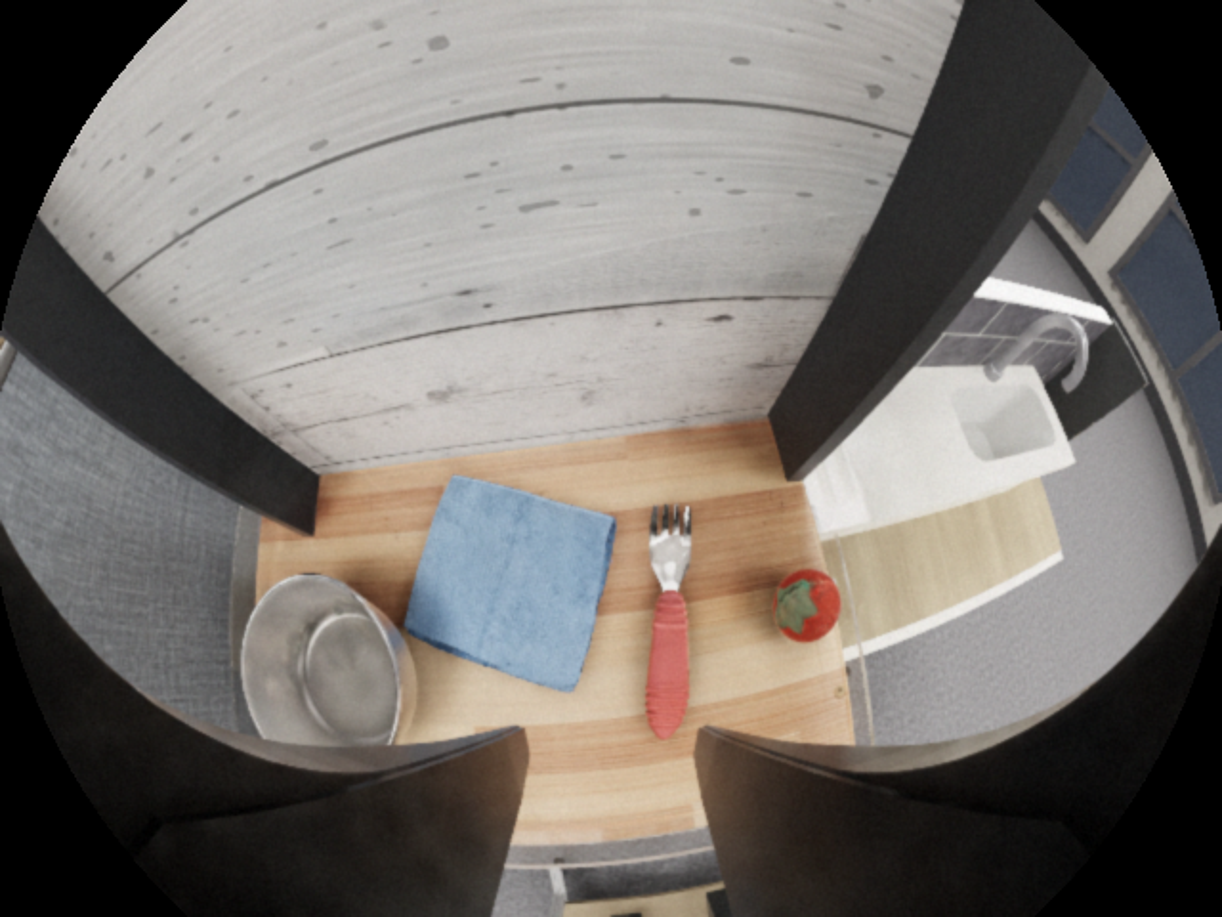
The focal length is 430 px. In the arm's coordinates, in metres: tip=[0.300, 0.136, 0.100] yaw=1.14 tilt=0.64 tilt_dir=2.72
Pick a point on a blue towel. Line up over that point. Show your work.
Blue towel: at (547, 564)
Where the gripper would land: (613, 680)
Error right in the image ≈ -0.037 m
Error up in the image ≈ 0.067 m
Image right, in the arm's axes = (cos(yaw), sin(yaw)) = (cos(1.14), sin(1.14)) = (0.418, 0.909)
Image up, in the arm's axes = (-sin(yaw), cos(yaw)) = (-0.909, 0.418)
Move = error right × image right + error up × image up = -0.037 × (0.418, 0.909) + 0.067 × (-0.909, 0.418) = (-0.076, -0.006) m
New position = tip + move = (0.300, 0.136) + (-0.076, -0.006) = (0.224, 0.130) m
Distance to move = √((-0.076)² + (-0.006)²) = 0.076 m
Lined up before moving (within 0.02 m)? 0.076 ≥ 0.02, so no
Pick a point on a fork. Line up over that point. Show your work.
Fork: at (671, 604)
Where the gripper would land: (613, 680)
Error right in the image ≈ 0.032 m
Error up in the image ≈ 0.043 m
Image right, in the arm's axes = (cos(yaw), sin(yaw)) = (cos(1.14), sin(1.14)) = (0.418, 0.909)
Image up, in the arm's axes = (-sin(yaw), cos(yaw)) = (-0.909, 0.418)
Move = error right × image right + error up × image up = 0.032 × (0.418, 0.909) + 0.043 × (-0.909, 0.418) = (-0.026, 0.047) m
New position = tip + move = (0.300, 0.136) + (-0.026, 0.047) = (0.274, 0.183) m
Distance to move = √((-0.026)² + 0.047²) = 0.054 m
Lined up before moving (within 0.02 m)? 0.054 ≥ 0.02, so no
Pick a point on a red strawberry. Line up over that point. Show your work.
Red strawberry: at (810, 614)
Where the gripper would land: (613, 680)
Error right in the image ≈ 0.102 m
Error up in the image ≈ 0.032 m
Image right, in the arm's axes = (cos(yaw), sin(yaw)) = (cos(1.14), sin(1.14)) = (0.418, 0.909)
Image up, in the arm's axes = (-sin(yaw), cos(yaw)) = (-0.909, 0.418)
Move = error right × image right + error up × image up = 0.102 × (0.418, 0.909) + 0.032 × (-0.909, 0.418) = (0.014, 0.106) m
New position = tip + move = (0.300, 0.136) + (0.014, 0.106) = (0.314, 0.242) m
Distance to move = √(0.014² + 0.106²) = 0.107 m
Lined up before moving (within 0.02 m)? 0.107 ≥ 0.02, so no
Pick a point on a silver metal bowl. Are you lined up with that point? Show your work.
Silver metal bowl: at (323, 658)
Where the gripper would land: (613, 680)
Error right in the image ≈ -0.188 m
Error up in the image ≈ -0.007 m, after correcting for the viewing angle (in raw pixels, the point is above the landing spot)
Image right, in the arm's axes = (cos(yaw), sin(yaw)) = (cos(1.14), sin(1.14)) = (0.418, 0.909)
Image up, in the arm's axes = (-sin(yaw), cos(yaw)) = (-0.909, 0.418)
Move = error right × image right + error up × image up = -0.188 × (0.418, 0.909) + (-0.007) × (-0.909, 0.418) = (-0.072, -0.174) m
New position = tip + move = (0.300, 0.136) + (-0.072, -0.174) = (0.228, -0.038) m
Distance to move = √((-0.072)² + (-0.174)²) = 0.188 m
Lined up (within 0.02 m)? 0.188 ≥ 0.02, so no
